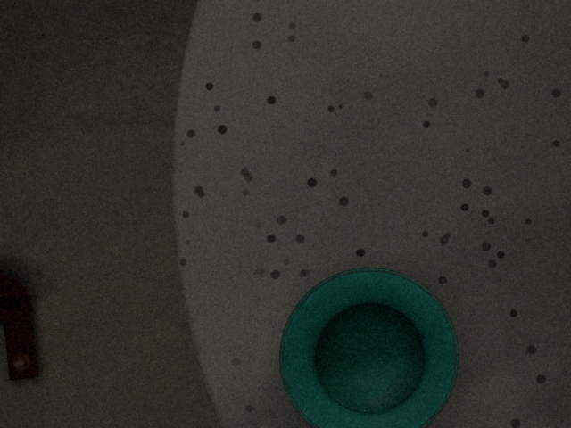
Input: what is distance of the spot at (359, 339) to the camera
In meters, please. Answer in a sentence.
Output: Along the camera's viewing axis, the spot at (359, 339) is 0.370 meters out.
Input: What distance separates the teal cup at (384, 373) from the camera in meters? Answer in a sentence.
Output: In camera coordinates, the teal cup at (384, 373) has a depth of 0.368 meters.
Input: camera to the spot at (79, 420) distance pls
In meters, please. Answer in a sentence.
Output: The depth at the spot at (79, 420) is 0.945 meters.
